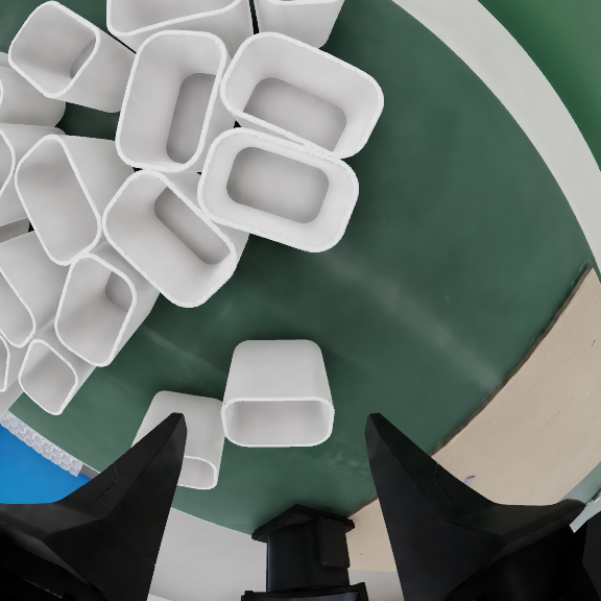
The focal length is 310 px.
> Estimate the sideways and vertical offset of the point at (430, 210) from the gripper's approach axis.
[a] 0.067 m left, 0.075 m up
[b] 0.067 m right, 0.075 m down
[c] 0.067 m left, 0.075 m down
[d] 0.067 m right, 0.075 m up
[d] 0.067 m right, 0.075 m up
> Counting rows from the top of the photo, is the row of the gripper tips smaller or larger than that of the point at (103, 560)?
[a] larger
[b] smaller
[b] smaller
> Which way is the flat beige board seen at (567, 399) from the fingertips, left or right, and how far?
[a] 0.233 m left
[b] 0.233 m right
[b] 0.233 m right
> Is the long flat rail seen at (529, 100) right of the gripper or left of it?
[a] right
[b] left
[a] right
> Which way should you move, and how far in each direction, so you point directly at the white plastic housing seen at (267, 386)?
0.003 m left, 0.011 m up
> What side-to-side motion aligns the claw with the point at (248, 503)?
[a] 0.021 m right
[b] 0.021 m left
[b] 0.021 m left
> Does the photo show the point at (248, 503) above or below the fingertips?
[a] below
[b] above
[a] below
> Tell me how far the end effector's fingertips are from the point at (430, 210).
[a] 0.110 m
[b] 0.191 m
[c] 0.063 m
[a] 0.110 m
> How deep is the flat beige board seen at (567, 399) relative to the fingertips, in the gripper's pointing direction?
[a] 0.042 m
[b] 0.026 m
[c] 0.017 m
[a] 0.042 m
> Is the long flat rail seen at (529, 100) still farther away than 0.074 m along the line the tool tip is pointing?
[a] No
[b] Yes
[a] No
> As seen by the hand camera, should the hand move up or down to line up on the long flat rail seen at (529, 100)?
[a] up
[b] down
[a] up
